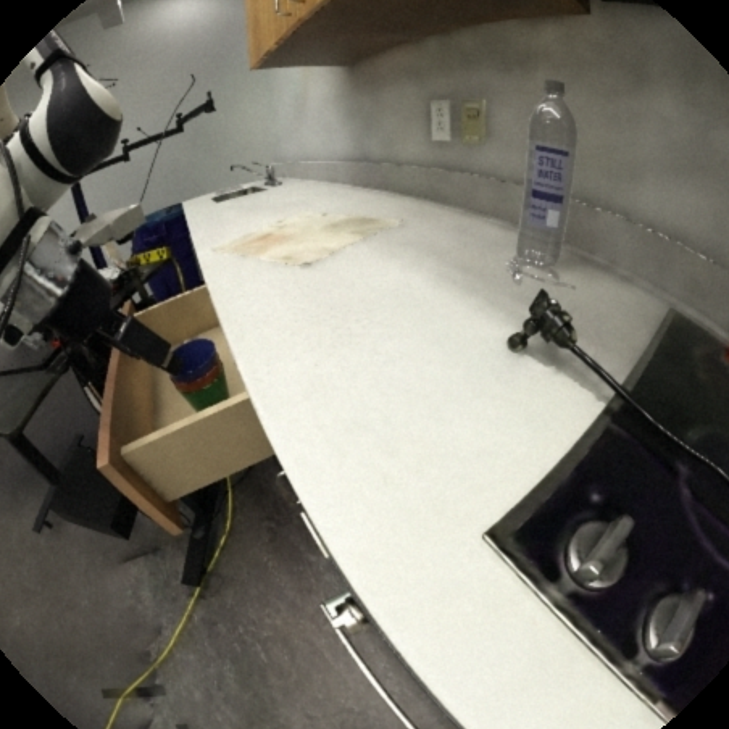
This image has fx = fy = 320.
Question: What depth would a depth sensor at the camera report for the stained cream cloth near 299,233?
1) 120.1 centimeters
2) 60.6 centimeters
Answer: 2

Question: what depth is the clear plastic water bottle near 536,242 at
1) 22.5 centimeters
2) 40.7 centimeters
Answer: 2

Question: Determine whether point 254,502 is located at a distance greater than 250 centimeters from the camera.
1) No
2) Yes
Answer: 1

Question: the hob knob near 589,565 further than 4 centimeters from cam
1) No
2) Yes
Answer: 2

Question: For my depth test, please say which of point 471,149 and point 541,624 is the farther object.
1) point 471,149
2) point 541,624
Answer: 1

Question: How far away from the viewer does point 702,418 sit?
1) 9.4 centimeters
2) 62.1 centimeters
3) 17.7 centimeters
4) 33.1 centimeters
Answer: 3

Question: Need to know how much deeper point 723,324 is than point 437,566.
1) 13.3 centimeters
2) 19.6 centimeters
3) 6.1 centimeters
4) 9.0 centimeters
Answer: 1

